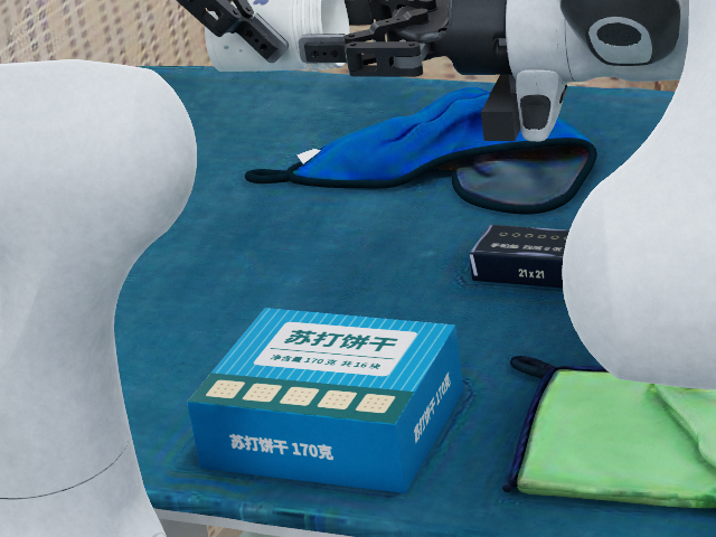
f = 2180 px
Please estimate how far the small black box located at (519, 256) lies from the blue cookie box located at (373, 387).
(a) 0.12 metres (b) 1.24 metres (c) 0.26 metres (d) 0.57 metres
c
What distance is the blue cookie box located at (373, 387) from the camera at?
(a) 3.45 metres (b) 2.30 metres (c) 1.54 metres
c
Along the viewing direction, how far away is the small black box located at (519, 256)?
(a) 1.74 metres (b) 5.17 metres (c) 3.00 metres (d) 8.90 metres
a
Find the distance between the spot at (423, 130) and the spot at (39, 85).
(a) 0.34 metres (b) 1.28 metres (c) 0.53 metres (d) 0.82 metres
d
